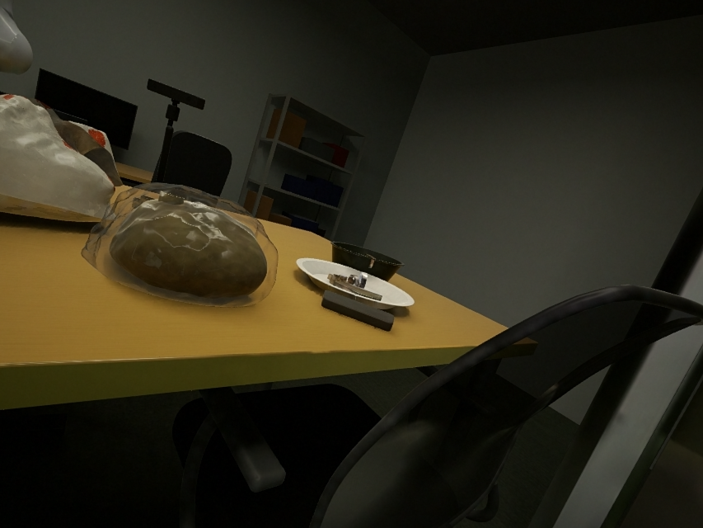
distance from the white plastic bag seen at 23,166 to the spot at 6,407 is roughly 30.9 centimetres
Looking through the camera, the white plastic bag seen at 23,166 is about 37.2 centimetres away.
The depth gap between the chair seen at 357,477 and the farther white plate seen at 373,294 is 25.2 centimetres.
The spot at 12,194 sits 36.7 centimetres from the camera.
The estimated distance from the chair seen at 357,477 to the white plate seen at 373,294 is 30.3 centimetres.
